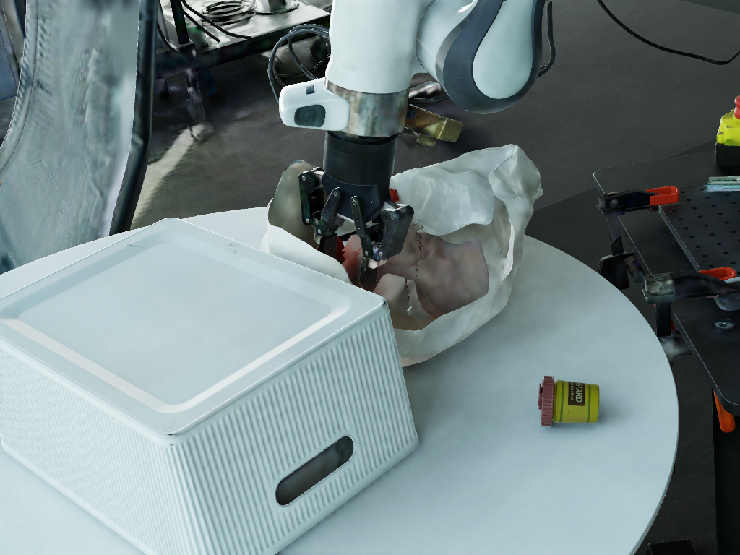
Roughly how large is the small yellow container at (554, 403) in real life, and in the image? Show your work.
Actual span ≈ 5.8 cm
Edge pixels: (538, 400), (599, 403)
Apparent span = sqrt((599 - 538)^2 + (403 - 400)^2) = 61 px
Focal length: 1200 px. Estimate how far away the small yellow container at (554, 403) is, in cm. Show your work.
Distance = focal length * actual span / apparent span = 1200 * 5.8 / 61 = 114.1 cm
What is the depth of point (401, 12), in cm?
115.2
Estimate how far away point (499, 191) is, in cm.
132.2
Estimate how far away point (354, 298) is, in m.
1.13
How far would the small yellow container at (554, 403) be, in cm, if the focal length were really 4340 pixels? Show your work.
Distance = focal length * actual span / apparent span = 4340 * 5.8 / 61 = 412.7 cm
